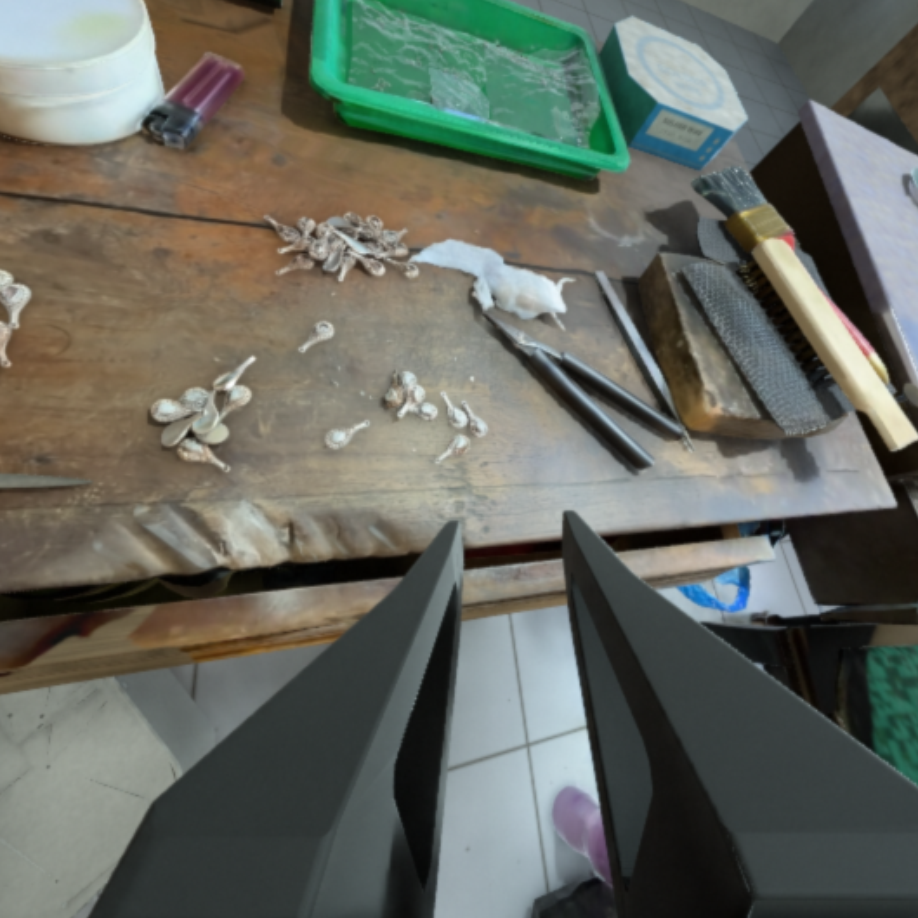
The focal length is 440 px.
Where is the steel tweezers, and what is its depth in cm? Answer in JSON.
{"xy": [637, 351], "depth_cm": 29.9}
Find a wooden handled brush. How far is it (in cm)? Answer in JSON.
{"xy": [854, 375], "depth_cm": 27.8}
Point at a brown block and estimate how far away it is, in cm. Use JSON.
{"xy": [686, 346], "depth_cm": 28.3}
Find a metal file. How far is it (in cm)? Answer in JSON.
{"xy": [6, 481], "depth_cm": 16.4}
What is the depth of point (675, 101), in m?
0.384
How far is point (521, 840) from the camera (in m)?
0.829
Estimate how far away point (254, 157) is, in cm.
26.5
